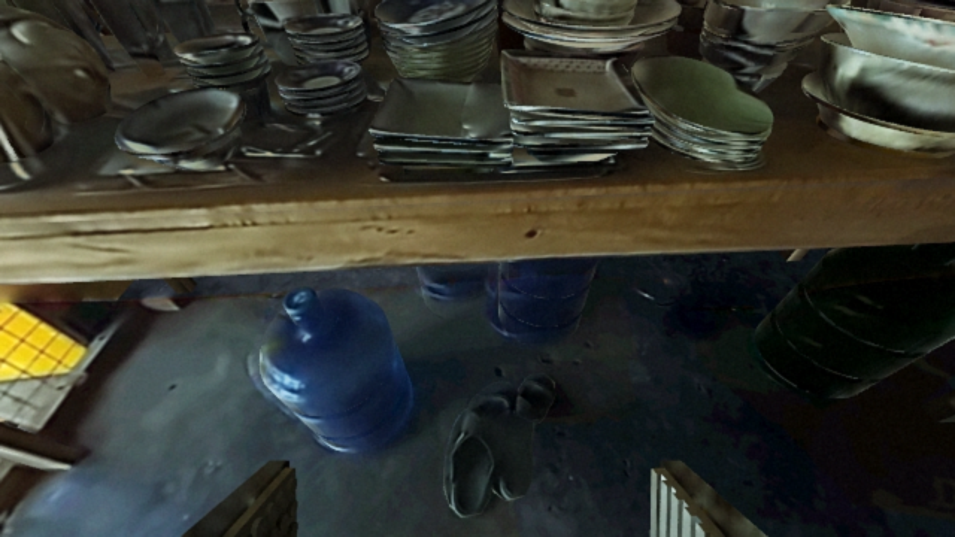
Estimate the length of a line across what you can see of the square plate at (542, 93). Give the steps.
Real size ≈ 11.5 cm
Edge pixels: (501, 80), (638, 90)
Size in pixels = √((638 − 501)² + (90 − 80)²) = 137 px
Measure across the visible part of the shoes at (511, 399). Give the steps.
Real size ≈ 20.6 cm
Edge pixels: (473, 399), (554, 399)
Size in pixels = 554 − 473 = 81 px
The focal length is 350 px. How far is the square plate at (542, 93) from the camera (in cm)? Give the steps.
Depth = focal length × real size ÷ size in pixels = 350 × 11.5 ÷ 137 = 29.4 cm
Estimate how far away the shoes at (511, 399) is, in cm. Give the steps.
Depth = focal length × real size ÷ size in pixels = 350 × 20.6 ÷ 81 = 89.0 cm
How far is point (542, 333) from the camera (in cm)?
96.1
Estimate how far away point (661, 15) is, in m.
0.379
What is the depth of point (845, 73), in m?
0.289
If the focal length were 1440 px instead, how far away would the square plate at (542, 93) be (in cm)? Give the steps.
Depth = focal length × real size ÷ size in pixels = 1440 × 11.5 ÷ 137 = 120.9 cm
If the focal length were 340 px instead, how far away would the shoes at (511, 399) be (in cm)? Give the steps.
Depth = focal length × real size ÷ size in pixels = 340 × 20.6 ÷ 81 = 86.5 cm
